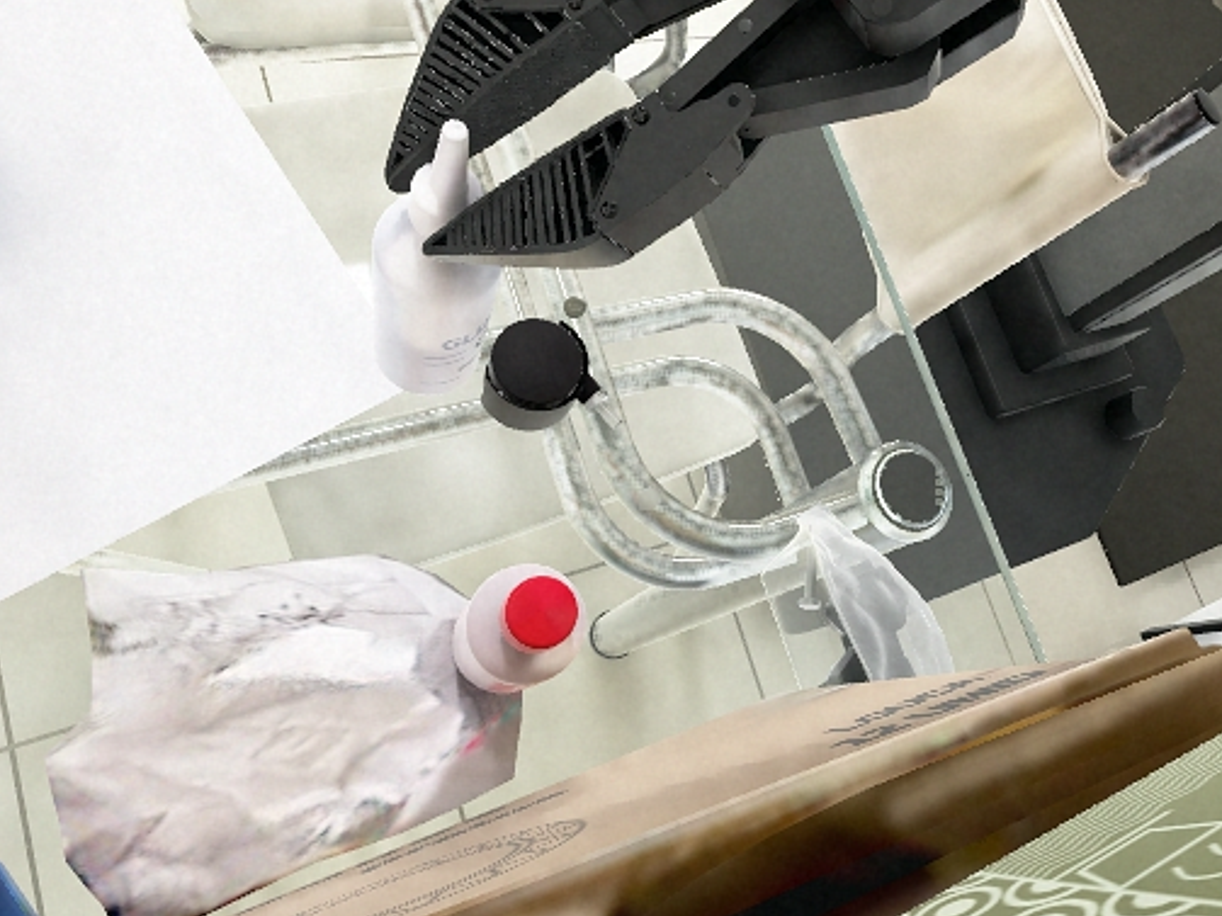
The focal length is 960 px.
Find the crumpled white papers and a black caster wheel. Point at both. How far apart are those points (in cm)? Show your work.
Crumpled white papers: pixel (202, 730), depth ≈ 33.8 cm
Black caster wheel: pixel (538, 368), depth ≈ 40.3 cm
Difference across the image ≈ 16.7 cm
Depth difference = 40.3 − 33.8 = 6.5 cm
Total distance = √(difference across the image² + depth difference²) = √(16.7² + 6.5²) = 17.9 cm
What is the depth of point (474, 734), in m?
0.361
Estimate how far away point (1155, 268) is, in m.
0.940
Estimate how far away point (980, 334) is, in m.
1.109
